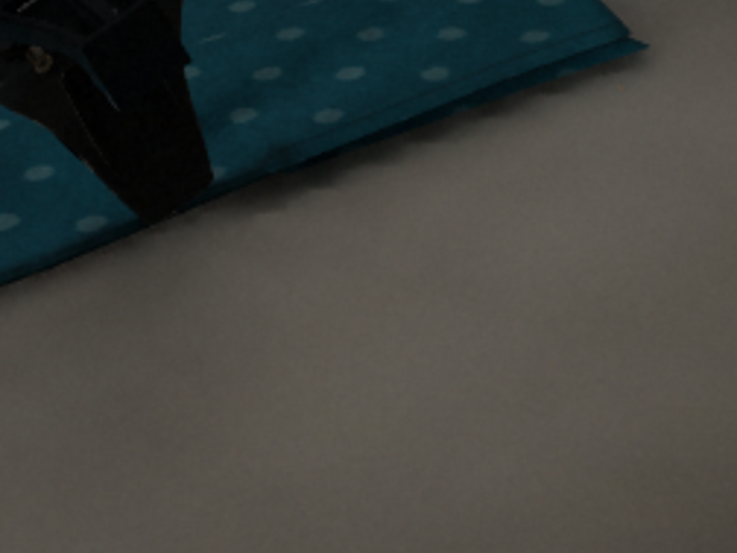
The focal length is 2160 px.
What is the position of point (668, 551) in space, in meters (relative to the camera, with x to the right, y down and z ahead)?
(0.063, 0.058, 0.450)

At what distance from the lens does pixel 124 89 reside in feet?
1.558

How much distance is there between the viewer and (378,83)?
2.048 ft

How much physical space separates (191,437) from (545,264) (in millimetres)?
105

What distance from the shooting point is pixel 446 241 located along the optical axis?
56.5cm

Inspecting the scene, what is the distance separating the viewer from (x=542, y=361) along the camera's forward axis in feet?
1.686

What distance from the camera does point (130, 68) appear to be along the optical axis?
473 millimetres

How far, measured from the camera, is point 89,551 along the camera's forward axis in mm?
474

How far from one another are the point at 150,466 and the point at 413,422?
61mm

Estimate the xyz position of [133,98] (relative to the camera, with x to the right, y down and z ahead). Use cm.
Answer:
(-5.2, -3.9, 47.7)

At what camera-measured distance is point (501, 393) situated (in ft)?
1.656

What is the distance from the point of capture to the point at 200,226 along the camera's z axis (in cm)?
58.6

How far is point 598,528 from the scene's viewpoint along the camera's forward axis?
0.459 meters

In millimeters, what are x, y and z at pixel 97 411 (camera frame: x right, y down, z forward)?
(-64, 32, 518)

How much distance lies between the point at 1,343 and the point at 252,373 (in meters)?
0.069

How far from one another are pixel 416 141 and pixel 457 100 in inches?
0.74
